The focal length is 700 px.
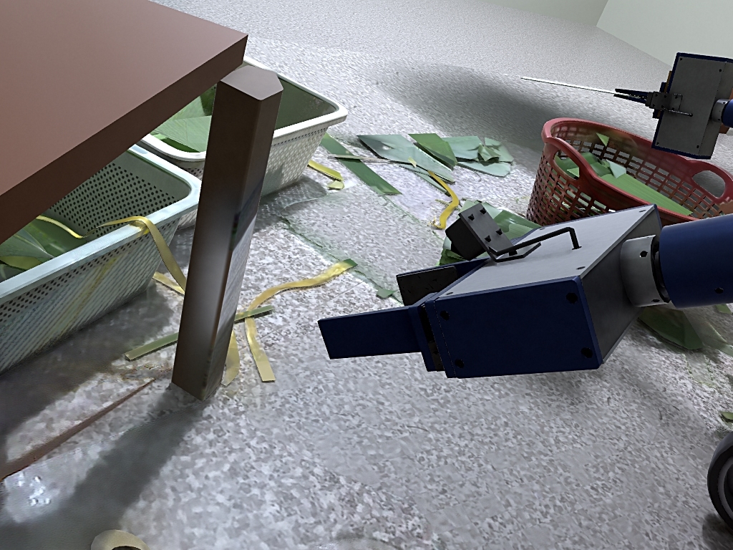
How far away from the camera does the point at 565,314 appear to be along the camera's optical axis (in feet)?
1.048

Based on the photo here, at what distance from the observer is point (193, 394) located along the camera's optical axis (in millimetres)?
858

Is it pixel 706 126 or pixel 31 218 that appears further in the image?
pixel 706 126

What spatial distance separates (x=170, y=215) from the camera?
87.7cm

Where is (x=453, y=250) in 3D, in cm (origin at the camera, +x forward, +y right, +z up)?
(42.3, 5.3, 1.5)

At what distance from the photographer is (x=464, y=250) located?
16.32 inches

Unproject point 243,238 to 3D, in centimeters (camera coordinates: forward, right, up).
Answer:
(74.3, -13.1, 3.9)

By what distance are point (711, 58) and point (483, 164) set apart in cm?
77.5

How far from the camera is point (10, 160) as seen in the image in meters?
0.372

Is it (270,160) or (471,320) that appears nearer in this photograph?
(471,320)

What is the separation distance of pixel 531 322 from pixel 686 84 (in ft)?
3.084

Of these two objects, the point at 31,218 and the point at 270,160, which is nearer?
the point at 31,218

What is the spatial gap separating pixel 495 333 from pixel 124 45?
396mm

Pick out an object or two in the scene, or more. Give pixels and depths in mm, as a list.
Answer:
- brown wooden pole (242,135): 656 mm
- draped yellow ribbon (173,268): 856 mm
- loose banana leaf scraps (456,144): 1820 mm
- red plastic basket (573,132): 1595 mm

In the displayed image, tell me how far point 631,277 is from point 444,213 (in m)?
1.144

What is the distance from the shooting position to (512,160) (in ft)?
6.187

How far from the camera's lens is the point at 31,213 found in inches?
14.99

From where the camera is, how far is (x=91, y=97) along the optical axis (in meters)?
0.463
